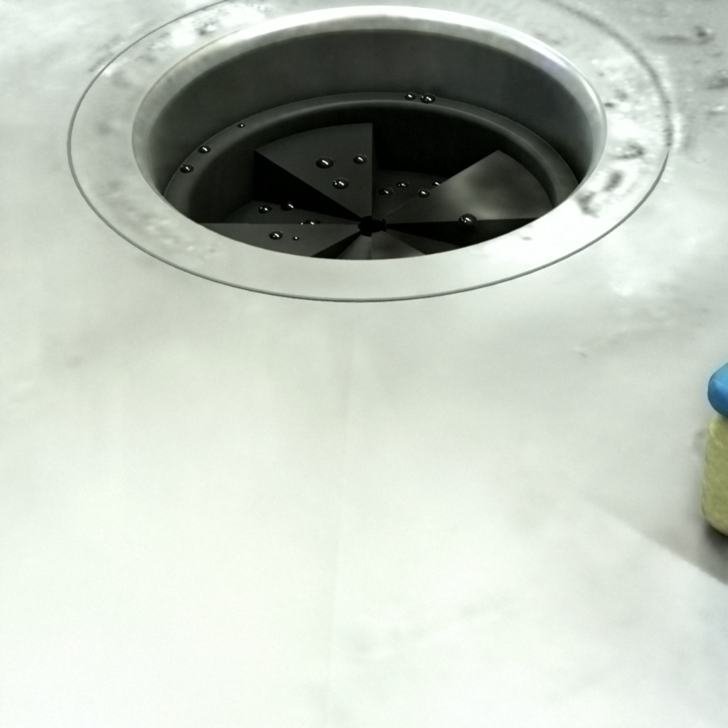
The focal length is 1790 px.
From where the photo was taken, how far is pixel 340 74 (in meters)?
0.39

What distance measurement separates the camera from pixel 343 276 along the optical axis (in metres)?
0.30

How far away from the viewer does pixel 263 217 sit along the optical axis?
377 millimetres

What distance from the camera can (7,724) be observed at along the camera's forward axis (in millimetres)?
228

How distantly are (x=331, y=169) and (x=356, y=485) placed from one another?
0.12m

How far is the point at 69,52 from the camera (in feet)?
1.20

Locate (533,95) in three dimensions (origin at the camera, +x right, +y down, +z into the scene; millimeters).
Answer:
(35, -56, 371)

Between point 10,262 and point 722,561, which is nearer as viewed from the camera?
point 722,561

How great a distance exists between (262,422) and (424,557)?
39 mm

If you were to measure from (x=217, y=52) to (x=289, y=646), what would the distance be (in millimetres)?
167

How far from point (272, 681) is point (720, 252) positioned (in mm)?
119

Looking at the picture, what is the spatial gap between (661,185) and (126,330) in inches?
3.99

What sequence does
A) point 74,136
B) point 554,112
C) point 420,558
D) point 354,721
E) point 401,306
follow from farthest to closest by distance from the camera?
point 554,112, point 74,136, point 401,306, point 420,558, point 354,721

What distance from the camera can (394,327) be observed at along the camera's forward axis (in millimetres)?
294

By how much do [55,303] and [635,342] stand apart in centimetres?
9.6

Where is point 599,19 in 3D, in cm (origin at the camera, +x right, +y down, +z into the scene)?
(4.9, -7.1, 36.9)

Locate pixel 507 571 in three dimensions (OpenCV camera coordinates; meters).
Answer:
(0.020, 0.029, 0.248)

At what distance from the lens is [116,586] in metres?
0.25

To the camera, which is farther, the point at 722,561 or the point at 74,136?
the point at 74,136

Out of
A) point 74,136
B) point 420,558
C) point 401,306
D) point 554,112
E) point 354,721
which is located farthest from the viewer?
point 554,112

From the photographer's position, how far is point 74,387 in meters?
0.28

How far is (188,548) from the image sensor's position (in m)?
0.25
